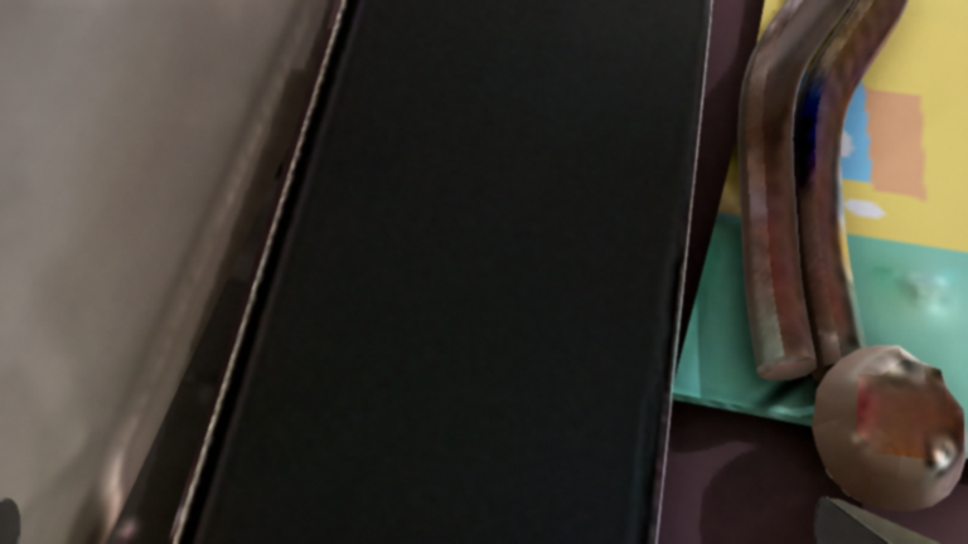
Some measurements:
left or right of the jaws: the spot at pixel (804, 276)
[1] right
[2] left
1
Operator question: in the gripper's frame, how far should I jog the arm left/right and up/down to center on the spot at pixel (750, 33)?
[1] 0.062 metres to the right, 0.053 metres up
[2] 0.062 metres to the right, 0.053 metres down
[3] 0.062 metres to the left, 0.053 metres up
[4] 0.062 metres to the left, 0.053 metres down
1
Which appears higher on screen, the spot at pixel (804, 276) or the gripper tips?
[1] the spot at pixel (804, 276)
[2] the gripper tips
1
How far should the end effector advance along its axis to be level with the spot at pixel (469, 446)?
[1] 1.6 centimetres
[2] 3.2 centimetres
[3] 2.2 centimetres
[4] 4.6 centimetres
2
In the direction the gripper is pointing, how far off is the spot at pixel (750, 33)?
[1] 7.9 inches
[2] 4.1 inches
2
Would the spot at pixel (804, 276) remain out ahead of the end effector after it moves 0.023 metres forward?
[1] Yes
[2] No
1
